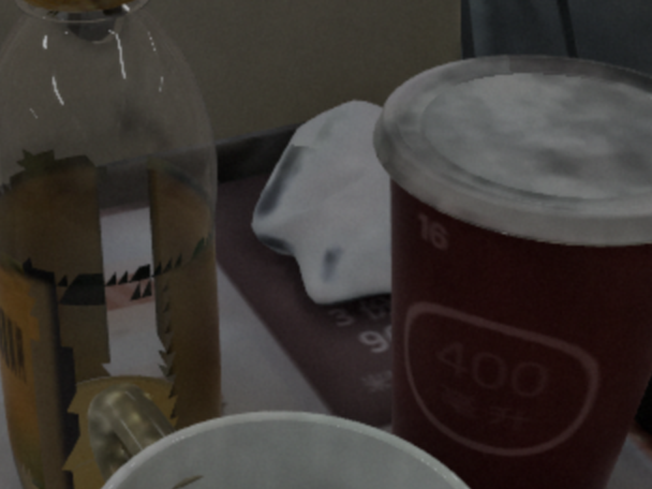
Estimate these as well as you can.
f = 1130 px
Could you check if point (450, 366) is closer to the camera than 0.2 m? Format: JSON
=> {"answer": false}
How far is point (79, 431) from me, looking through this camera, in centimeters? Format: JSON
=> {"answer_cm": 28.6}
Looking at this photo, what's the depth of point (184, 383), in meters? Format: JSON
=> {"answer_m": 0.291}
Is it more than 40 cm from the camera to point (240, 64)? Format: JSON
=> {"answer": true}
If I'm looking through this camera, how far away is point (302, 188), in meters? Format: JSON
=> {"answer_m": 0.462}
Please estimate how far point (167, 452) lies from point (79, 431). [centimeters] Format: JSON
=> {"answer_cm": 6.7}
